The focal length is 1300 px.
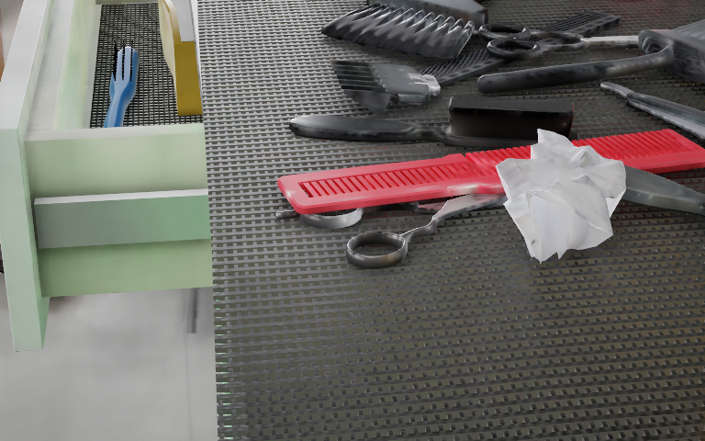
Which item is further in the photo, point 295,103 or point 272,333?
point 295,103

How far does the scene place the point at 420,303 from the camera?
0.50m

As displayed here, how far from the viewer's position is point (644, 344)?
474mm

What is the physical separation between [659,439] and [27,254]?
472 mm

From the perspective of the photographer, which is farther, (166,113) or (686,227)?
(166,113)

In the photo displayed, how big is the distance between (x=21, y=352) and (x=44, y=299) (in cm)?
160.9

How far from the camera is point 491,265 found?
20.76 inches

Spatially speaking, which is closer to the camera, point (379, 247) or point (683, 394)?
point (683, 394)

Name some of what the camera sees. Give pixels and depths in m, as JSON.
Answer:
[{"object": "silver scissors", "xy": [327, 222], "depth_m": 0.552}, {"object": "cutting scissors", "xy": [492, 28], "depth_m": 0.784}, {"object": "white crumpled tissue", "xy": [543, 204], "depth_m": 0.493}, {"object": "red comb", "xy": [420, 185], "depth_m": 0.573}, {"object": "black clipper guard", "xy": [378, 85], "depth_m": 0.684}, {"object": "small black brush", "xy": [480, 127], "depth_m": 0.632}]

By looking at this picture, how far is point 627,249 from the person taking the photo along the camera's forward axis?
1.776ft

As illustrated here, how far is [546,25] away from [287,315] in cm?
39.7

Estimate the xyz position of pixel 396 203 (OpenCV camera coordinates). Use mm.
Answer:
(19, -7, 568)

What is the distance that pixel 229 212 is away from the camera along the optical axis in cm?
57.0

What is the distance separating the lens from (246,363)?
18.09 inches

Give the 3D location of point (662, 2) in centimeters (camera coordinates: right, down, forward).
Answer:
(20.7, -14.6, 86.5)

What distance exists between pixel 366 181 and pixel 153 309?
6.542 ft

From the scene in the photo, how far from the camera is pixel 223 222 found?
56.2cm

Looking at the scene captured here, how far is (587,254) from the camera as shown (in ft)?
1.77
